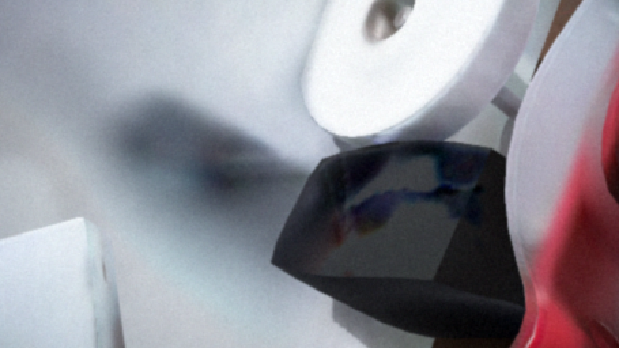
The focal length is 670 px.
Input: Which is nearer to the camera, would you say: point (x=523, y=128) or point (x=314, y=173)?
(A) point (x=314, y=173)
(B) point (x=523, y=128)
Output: B
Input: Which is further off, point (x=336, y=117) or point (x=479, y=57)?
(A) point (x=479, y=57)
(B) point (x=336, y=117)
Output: B
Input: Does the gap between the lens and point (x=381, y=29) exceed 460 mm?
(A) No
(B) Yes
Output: A
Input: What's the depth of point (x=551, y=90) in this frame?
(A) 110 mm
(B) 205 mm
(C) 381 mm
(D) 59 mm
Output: B
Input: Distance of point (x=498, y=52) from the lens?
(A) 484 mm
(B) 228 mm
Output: B
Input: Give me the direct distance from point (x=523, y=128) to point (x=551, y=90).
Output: 16 mm.
